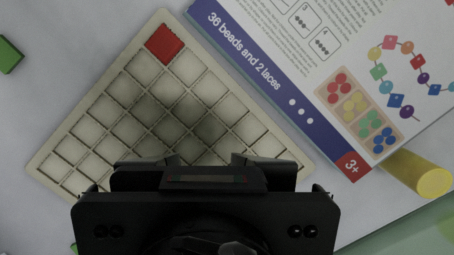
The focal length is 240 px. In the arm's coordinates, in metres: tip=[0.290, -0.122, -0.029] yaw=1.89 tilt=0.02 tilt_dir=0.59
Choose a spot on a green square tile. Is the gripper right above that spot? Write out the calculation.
Green square tile: pixel (4, 48)
Going straight down, the gripper lands at: (205, 136)
Error right in the image: about -0.177 m
Error up in the image: about 0.085 m
Image right, in the arm's axes = (cos(yaw), sin(yaw)) = (cos(1.89), sin(1.89)) = (-0.314, 0.949)
Image up, in the arm's axes = (-sin(yaw), cos(yaw)) = (-0.949, -0.314)
Move = error right * image right + error up * image up = -0.177 * (-0.314, 0.949) + 0.085 * (-0.949, -0.314) = (-0.025, -0.195) m
New position = tip + move = (0.290, -0.122) + (-0.025, -0.195) = (0.265, -0.317) m
Length of the move = sqrt((-0.025)^2 + (-0.195)^2) = 0.197 m
Lined up (within 0.02 m)? 0.197 >= 0.02, so no
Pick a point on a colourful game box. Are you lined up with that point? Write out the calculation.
Colourful game box: pixel (332, 42)
Going straight down, the gripper lands at: (205, 136)
Error right in the image: about 0.098 m
Error up in the image: about 0.090 m
Image right, in the arm's axes = (cos(yaw), sin(yaw)) = (cos(1.89), sin(1.89)) = (-0.314, 0.949)
Image up, in the arm's axes = (-sin(yaw), cos(yaw)) = (-0.949, -0.314)
Move = error right * image right + error up * image up = 0.098 * (-0.314, 0.949) + 0.090 * (-0.949, -0.314) = (-0.116, 0.065) m
New position = tip + move = (0.290, -0.122) + (-0.116, 0.065) = (0.174, -0.057) m
Length of the move = sqrt((-0.116)^2 + 0.065^2) = 0.133 m
Lined up (within 0.02 m)? 0.133 >= 0.02, so no
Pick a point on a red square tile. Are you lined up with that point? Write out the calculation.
Red square tile: pixel (160, 41)
Going straight down, the gripper lands at: (205, 136)
Error right in the image: about -0.038 m
Error up in the image: about 0.091 m
Image right, in the arm's axes = (cos(yaw), sin(yaw)) = (cos(1.89), sin(1.89)) = (-0.314, 0.949)
Image up, in the arm's axes = (-sin(yaw), cos(yaw)) = (-0.949, -0.314)
Move = error right * image right + error up * image up = -0.038 * (-0.314, 0.949) + 0.091 * (-0.949, -0.314) = (-0.074, -0.065) m
New position = tip + move = (0.290, -0.122) + (-0.074, -0.065) = (0.216, -0.187) m
Length of the move = sqrt((-0.074)^2 + (-0.065)^2) = 0.098 m
Lined up (within 0.02 m)? 0.098 >= 0.02, so no
